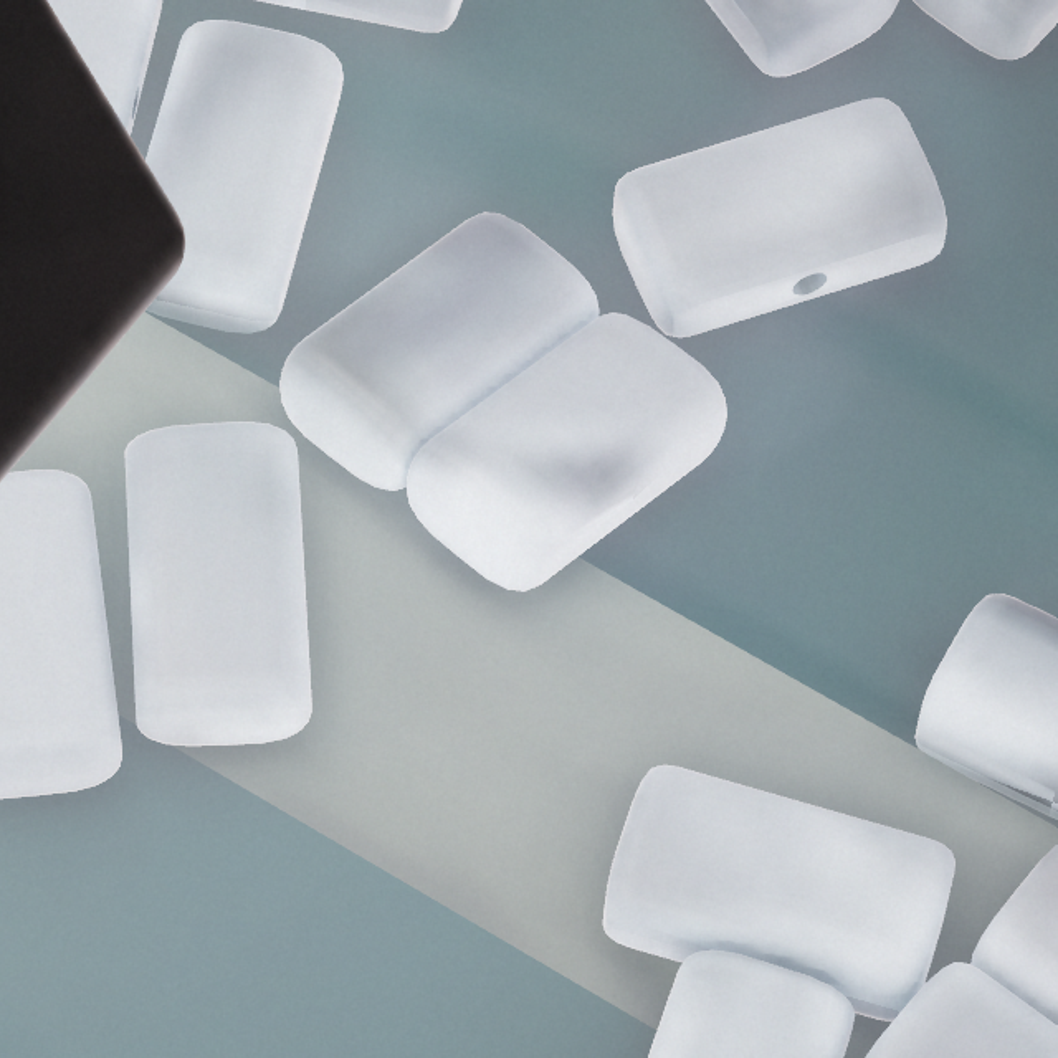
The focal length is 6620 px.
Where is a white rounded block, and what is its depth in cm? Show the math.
Location: (797, 230)
Edges: (626, 263), (930, 170)
Size in pixels = √((930 - 626)² + (263 - 170)²) = 318 px
Actual size ≈ 3.4 cm
Depth = focal length · actual size / size in pixels = 6620 · 3.4 / 318 = 70.8 cm
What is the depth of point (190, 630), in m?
0.669
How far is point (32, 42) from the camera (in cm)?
46.6
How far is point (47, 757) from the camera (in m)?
0.665
